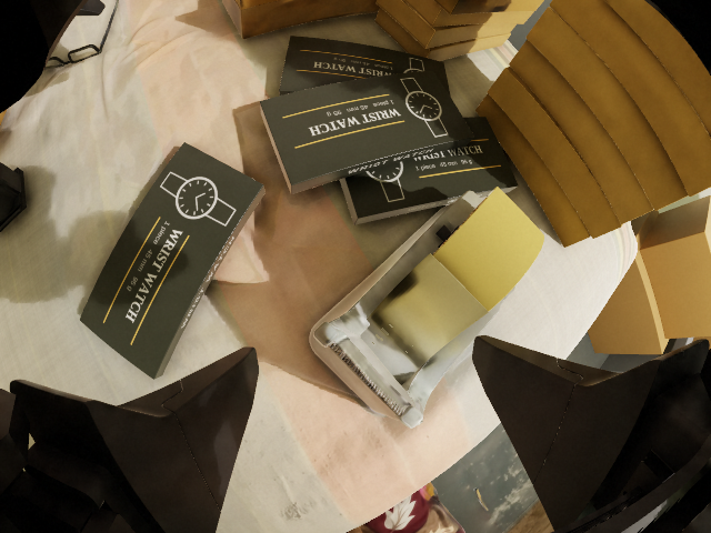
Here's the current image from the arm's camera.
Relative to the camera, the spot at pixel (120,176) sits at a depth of 0.256 m.
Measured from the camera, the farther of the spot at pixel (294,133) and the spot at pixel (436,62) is the spot at pixel (436,62).
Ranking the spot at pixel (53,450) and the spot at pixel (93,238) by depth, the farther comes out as the spot at pixel (93,238).
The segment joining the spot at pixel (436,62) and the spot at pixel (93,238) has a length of 0.447 m.
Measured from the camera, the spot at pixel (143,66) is 0.269 m away.
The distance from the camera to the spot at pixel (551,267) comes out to 0.318 m.
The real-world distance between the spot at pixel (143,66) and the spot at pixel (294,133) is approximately 0.246 m.
